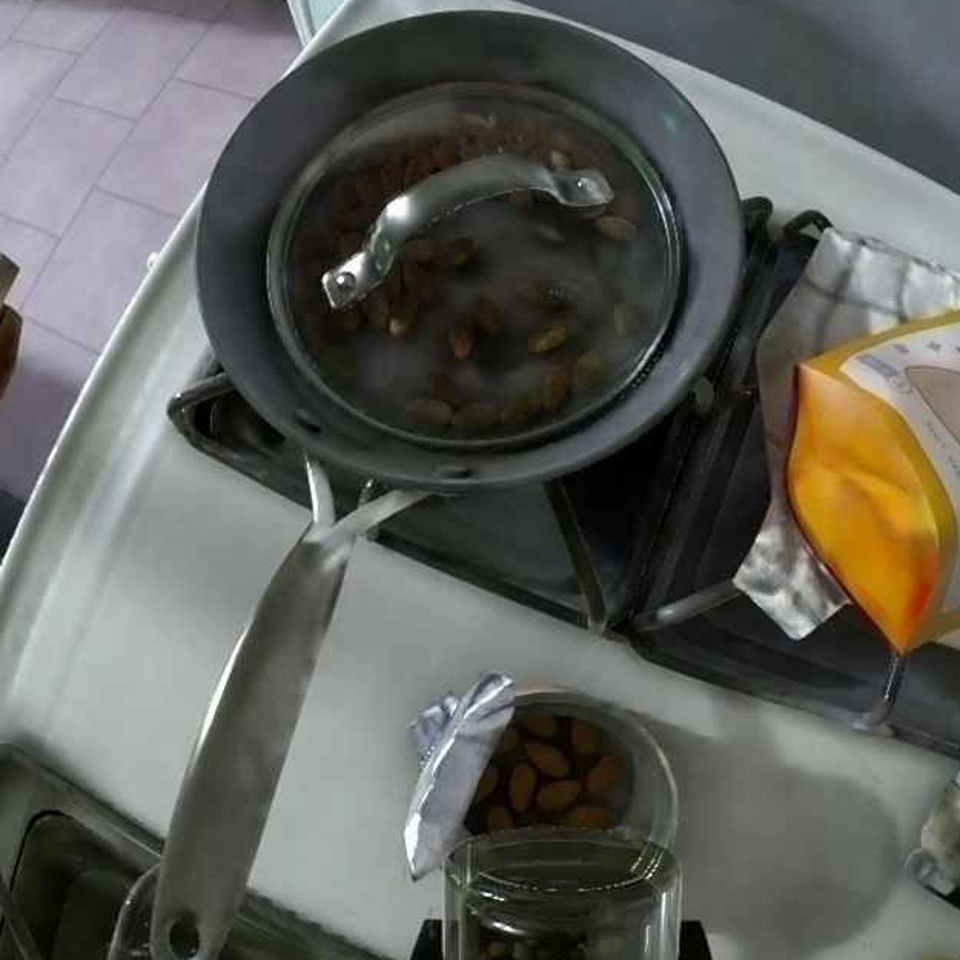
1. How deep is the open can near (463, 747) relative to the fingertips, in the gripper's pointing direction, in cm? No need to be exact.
around 10 cm
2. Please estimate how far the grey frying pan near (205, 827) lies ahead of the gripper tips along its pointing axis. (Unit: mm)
around 41 mm
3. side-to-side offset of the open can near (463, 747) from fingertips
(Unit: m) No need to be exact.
0.03 m to the left
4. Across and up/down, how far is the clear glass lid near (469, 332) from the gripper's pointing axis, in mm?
36 mm to the left, then 151 mm up
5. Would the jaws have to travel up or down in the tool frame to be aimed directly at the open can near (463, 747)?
up
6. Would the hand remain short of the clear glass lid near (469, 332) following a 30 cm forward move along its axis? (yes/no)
no
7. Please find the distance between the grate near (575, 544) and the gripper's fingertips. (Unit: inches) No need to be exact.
around 6 in
